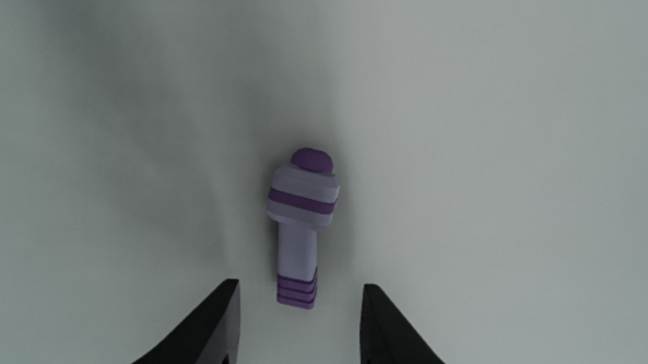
Let me know the depth of the point at (281, 296). A rough figure will do. Say it as you would aloud. Twelve centimetres
